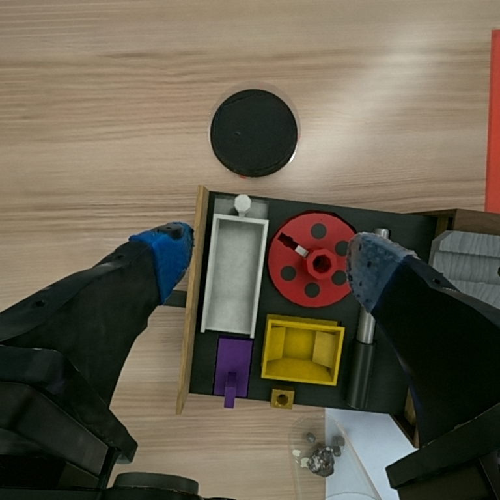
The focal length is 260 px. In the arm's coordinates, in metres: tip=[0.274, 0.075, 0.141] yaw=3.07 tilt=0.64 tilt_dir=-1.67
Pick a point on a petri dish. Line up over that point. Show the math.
Petri dish: pixel (243, 118)
Spot straight below the gripper: (260, 227)
Offset right in the picture ≈ -0.021 m
Offset up in the picture ≈ 0.104 m
Picture right, in the arm's axes = (cos(yaw), sin(yaw)) = (cos(3.07), sin(3.07)) = (-0.997, 0.072)
Picture up, in the arm's axes = (-sin(yaw), cos(yaw)) = (-0.072, -0.997)
Move = offset right · picture right + offset up · picture up = -0.021 · (-0.997, 0.072) + 0.104 · (-0.072, -0.997) = (0.013, -0.105) m
Target = tip + move = (0.274, 0.075) + (0.013, -0.105) = (0.287, -0.030) m
Distance to move = √(0.013² + (-0.105)²) = 0.106 m
Lined up to begin with (within 0.02 m)? 0.106 ≥ 0.02, so no
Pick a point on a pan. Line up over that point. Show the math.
Pan: pixel (232, 278)
Spot straight below the gripper: (260, 227)
Offset right in the picture ≈ -0.020 m
Offset up in the picture ≈ -0.043 m
Picture right, in the arm's axes = (cos(yaw), sin(yaw)) = (cos(3.07), sin(3.07)) = (-0.997, 0.072)
Picture up, in the arm's axes = (-sin(yaw), cos(yaw)) = (-0.072, -0.997)
Move = offset right · picture right + offset up · picture up = -0.020 · (-0.997, 0.072) + (-0.043) · (-0.072, -0.997) = (0.023, 0.041) m
Target = tip + move = (0.274, 0.075) + (0.023, 0.041) = (0.297, 0.116) m
Distance to move = √(0.023² + 0.041²) = 0.047 m
Lined up to begin with (within 0.02 m)? 0.047 ≥ 0.02, so no
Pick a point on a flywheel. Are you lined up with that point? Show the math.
Flywheel: pixel (331, 273)
Spot straight below the gripper: (260, 227)
Offset right in the picture ≈ 0.053 m
Offset up in the picture ≈ -0.029 m
Picture right, in the arm's axes = (cos(yaw), sin(yaw)) = (cos(3.07), sin(3.07)) = (-0.997, 0.072)
Picture up, in the arm's axes = (-sin(yaw), cos(yaw)) = (-0.072, -0.997)
Move = offset right · picture right + offset up · picture up = 0.053 · (-0.997, 0.072) + (-0.029) · (-0.072, -0.997) = (-0.051, 0.033) m
Target = tip + move = (0.274, 0.075) + (-0.051, 0.033) = (0.223, 0.108) m
Distance to move = √((-0.051)² + 0.033²) = 0.061 m
Lined up (within 0.02 m)? 0.061 ≥ 0.02, so no
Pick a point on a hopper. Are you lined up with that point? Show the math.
Hopper: pixel (331, 346)
Spot straight below the gripper: (260, 227)
Offset right in the picture ≈ 0.065 m
Offset up in the picture ≈ -0.092 m
Picture right, in the arm's axes = (cos(yaw), sin(yaw)) = (cos(3.07), sin(3.07)) = (-0.997, 0.072)
Picture up, in the arm's axes = (-sin(yaw), cos(yaw)) = (-0.072, -0.997)
Move = offset right · picture right + offset up · picture up = 0.065 · (-0.997, 0.072) + (-0.092) · (-0.072, -0.997) = (-0.058, 0.096) m
Target = tip + move = (0.274, 0.075) + (-0.058, 0.096) = (0.216, 0.171) m
Distance to move = √((-0.058)² + 0.096²) = 0.112 m
Lined up (within 0.02 m)? 0.112 ≥ 0.02, so no
